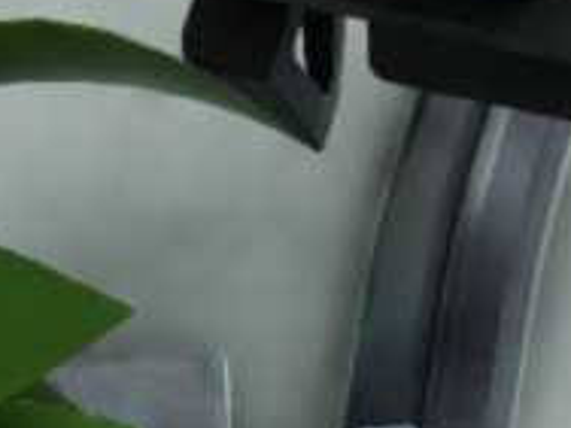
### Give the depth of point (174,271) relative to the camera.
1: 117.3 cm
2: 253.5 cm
1

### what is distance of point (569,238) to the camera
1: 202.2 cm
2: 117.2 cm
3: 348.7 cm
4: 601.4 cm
2

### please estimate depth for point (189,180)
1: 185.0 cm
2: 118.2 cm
2

